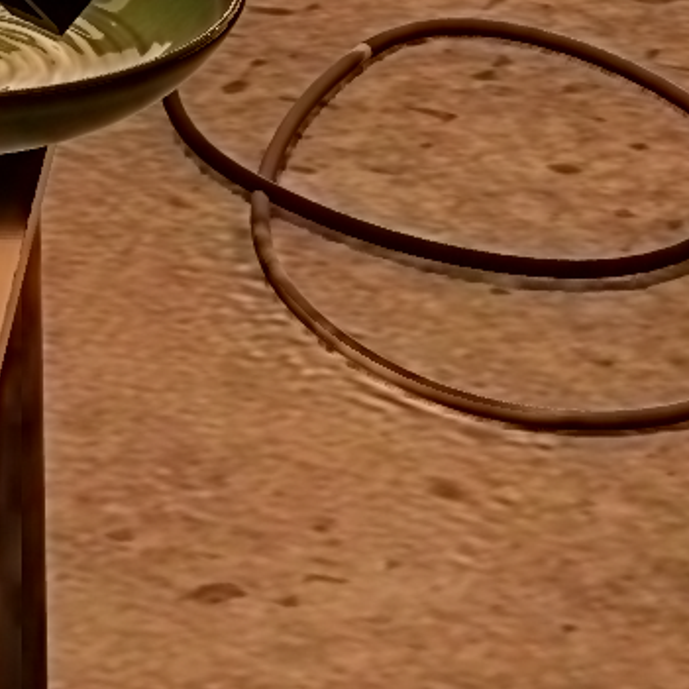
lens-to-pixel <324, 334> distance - 256 cm
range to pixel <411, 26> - 293 cm
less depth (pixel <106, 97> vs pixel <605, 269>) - Pixel <106, 97>
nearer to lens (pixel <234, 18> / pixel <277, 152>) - Pixel <234, 18>
